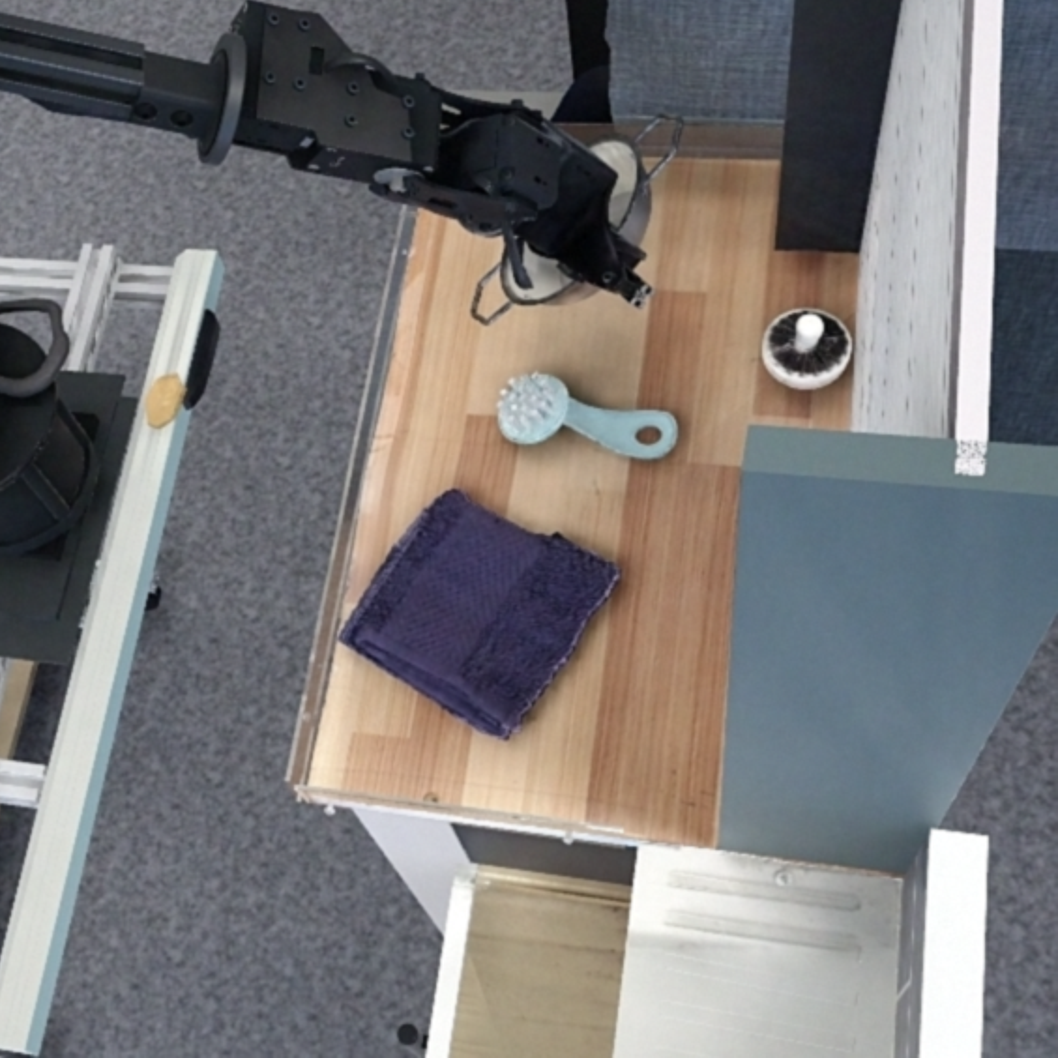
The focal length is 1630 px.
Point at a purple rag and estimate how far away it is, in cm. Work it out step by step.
Location: (515, 624)
Opposite edges: (391, 547), (567, 661)
Span in the image = √((567 − 391)² + (661 − 547)²) = 210 px
Actual span ≈ 11.2 cm
Depth = focal length × actual span / span in the image = 1630 × 11.2 / 210 = 86.9 cm
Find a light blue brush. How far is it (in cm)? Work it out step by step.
Location: (536, 411)
Opposite edges: (496, 404), (677, 427)
Span in the image = √((677 − 496)² + (427 − 404)²) = 182 px
Actual span ≈ 9.6 cm
Depth = focal length × actual span / span in the image = 1630 × 9.6 / 182 = 86.0 cm
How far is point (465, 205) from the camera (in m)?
0.671
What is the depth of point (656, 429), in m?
0.869
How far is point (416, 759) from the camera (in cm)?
81.9
